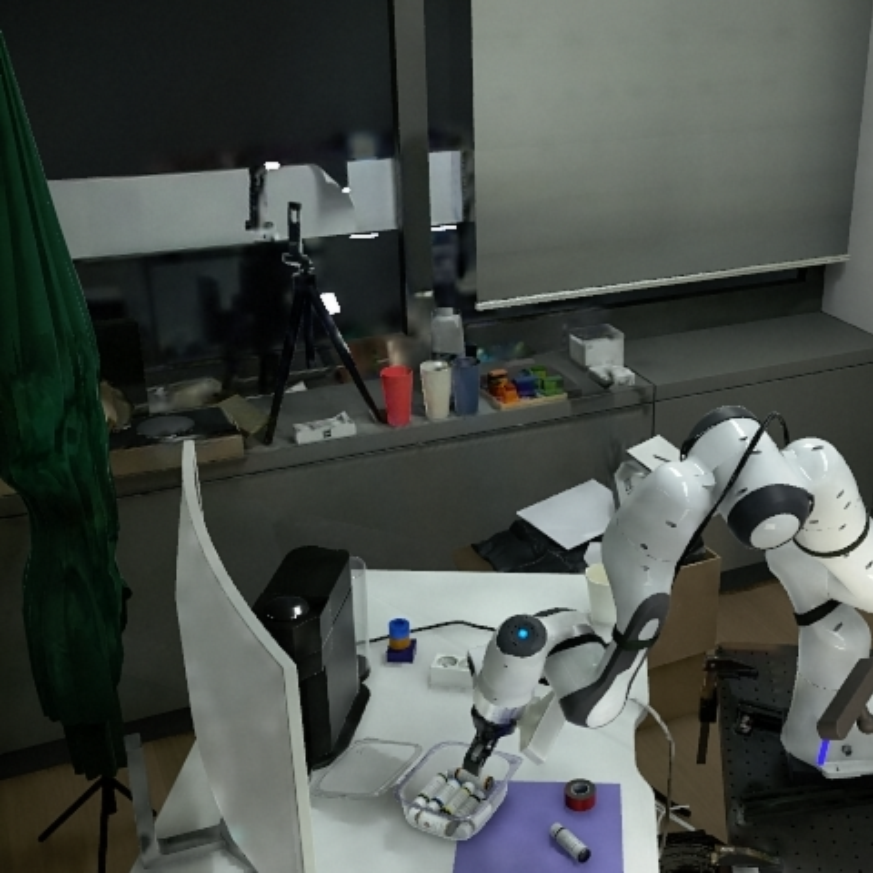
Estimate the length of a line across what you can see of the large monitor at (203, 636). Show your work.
Actual size: about 64.3 cm
Edge pixels: (184, 440), (224, 849)
Size in pixels = sqrt((224 - 184)^2 + (849 - 440)^2) = 411 px
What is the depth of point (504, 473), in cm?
350.1
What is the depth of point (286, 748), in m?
1.481
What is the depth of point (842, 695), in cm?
170.5
